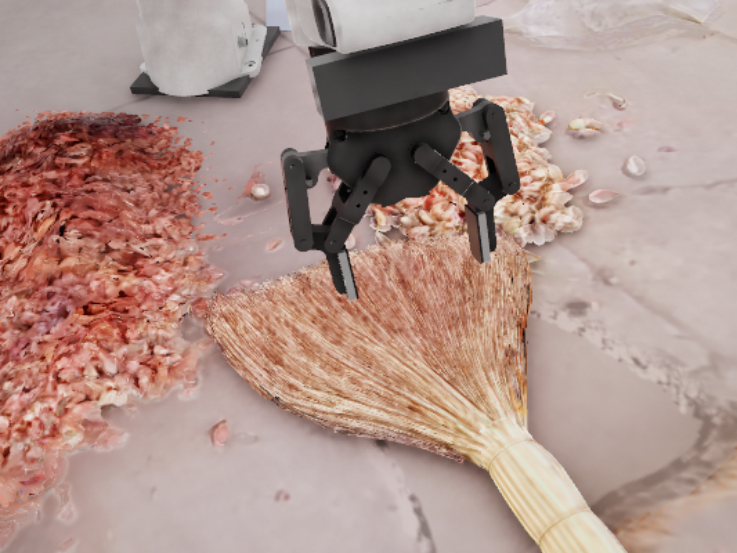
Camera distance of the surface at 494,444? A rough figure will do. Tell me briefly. Around 46 cm.
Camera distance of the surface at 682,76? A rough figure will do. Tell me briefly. Around 86 cm.
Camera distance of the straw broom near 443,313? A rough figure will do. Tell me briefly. Around 54 cm.
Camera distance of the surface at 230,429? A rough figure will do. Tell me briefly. Around 52 cm.
